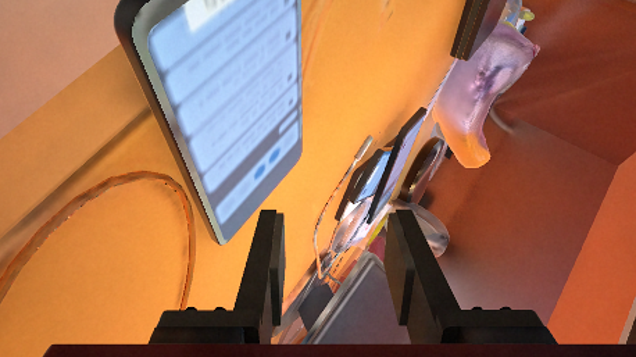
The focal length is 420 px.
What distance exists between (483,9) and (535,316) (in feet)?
1.457

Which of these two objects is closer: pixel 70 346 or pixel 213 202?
pixel 70 346

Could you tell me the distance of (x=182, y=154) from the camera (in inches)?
6.61

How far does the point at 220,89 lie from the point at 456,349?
0.124m

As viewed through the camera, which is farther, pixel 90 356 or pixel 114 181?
pixel 114 181

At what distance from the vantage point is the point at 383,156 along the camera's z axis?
470mm

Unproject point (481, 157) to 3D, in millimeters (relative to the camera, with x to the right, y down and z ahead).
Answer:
(250, -32, 651)

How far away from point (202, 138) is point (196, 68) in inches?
1.31

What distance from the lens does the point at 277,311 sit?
5.83 inches

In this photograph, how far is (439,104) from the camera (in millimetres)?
650

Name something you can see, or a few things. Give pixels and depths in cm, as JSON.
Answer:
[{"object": "lit phone", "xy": [236, 114], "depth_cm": 18.7}, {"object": "pink plastic bag", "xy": [489, 75], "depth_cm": 59.7}]

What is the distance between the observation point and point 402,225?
162 mm

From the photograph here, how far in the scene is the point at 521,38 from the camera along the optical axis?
0.625m

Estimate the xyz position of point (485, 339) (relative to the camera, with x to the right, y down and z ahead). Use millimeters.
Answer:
(42, 41, 107)

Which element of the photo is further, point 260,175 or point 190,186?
point 260,175

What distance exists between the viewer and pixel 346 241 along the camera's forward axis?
553mm

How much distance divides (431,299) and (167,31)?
4.48 inches

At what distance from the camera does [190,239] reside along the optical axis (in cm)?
22.4
